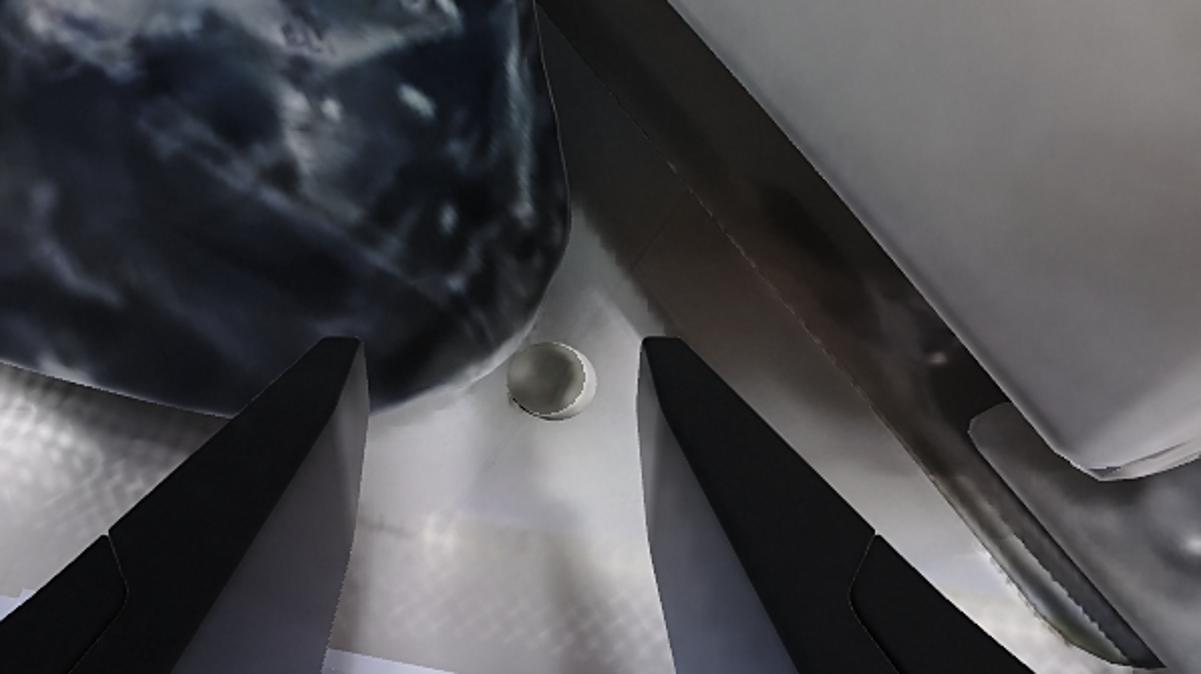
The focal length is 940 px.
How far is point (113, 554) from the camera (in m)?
0.065
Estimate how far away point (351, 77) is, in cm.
15.4
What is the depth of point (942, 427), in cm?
15.6
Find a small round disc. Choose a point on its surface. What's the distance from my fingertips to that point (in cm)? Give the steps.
Where the fingertips would meet: at (502, 376), depth: about 10.2 cm
Small round disc: at (560, 385), depth: about 15.9 cm
Ahead = object depth - fingertip depth = 15.9 - 10.2 = 5.7 cm
Right of the fingertips: about 0.8 cm
Down from the fingertips: about 1.1 cm
Total distance = sqrt(ahead^2 + right^2 + down^2) = sqrt(5.7^2 + 0.8^2 + 1.1^2) = 5.9 cm
